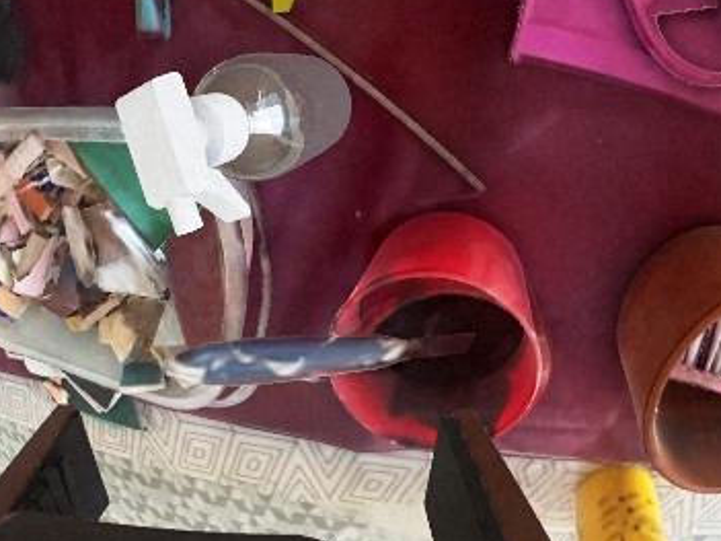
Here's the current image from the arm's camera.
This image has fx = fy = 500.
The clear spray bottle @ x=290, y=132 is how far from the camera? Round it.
Approximately 19 centimeters.
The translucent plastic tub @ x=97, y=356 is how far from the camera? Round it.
Approximately 33 centimeters.
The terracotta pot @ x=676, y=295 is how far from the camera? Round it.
Approximately 20 centimeters.
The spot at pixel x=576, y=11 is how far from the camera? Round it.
Approximately 21 centimeters.
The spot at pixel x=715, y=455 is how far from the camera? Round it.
Approximately 22 centimeters.
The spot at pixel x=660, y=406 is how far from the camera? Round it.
Approximately 26 centimeters.
